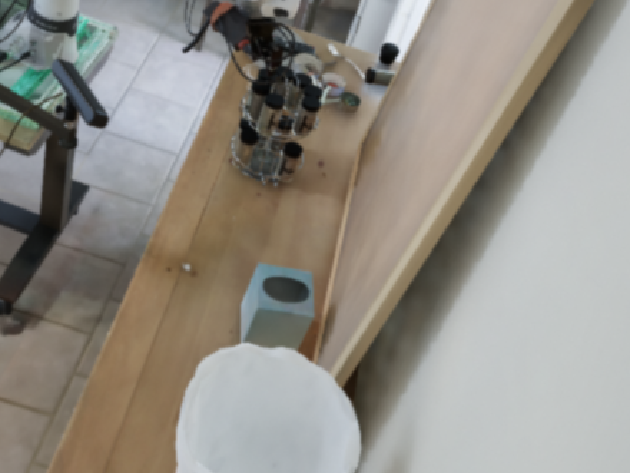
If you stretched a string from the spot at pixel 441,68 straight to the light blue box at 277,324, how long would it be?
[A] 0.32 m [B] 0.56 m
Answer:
B
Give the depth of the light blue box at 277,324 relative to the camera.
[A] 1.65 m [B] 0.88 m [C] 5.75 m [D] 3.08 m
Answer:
A
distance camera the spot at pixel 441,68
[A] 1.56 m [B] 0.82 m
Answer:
A
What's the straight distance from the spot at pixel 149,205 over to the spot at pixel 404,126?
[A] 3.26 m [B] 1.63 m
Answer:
B
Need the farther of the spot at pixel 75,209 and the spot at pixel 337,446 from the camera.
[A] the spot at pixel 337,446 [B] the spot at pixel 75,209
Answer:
B
